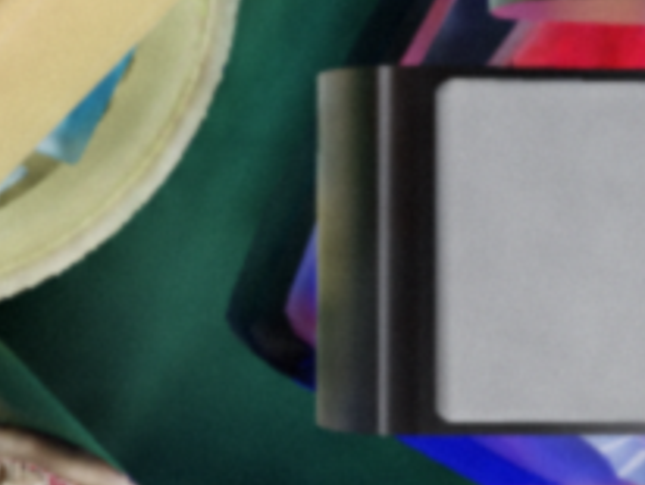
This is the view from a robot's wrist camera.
Prompt: Estimate the distance from the camera to the spot at pixel (521, 233). Answer in centimetres. No need to be exact. Tell me briefly.
Response: It's roughly 11 cm from the lens.

Prompt: What's the distance from my viewpoint to the spot at pixel (540, 455), in centimetres? No need to be exact. Tell me briefly.
Response: Around 21 cm.

Prompt: Estimate the camera's range to the spot at pixel (380, 211). Answer in centimetres. No need to be exact. Tell me briefly.
Response: The camera is 11 cm from the spot at pixel (380, 211).

Prompt: distance camera the spot at pixel (92, 201)
Answer in centimetres. No need to be exact. Tell me briefly.
Response: Depth: 20 cm.

Prompt: what is the distance from camera to the spot at pixel (1, 436) minus the distance to the spot at pixel (515, 414)
Answer in centimetres. No need to be exact. Tell me briefly.
Response: About 6 cm.

Prompt: Find the depth of the spot at pixel (173, 292). Answer in centimetres. No need to be exact. Tell me briefly.
Response: It's about 23 cm away.

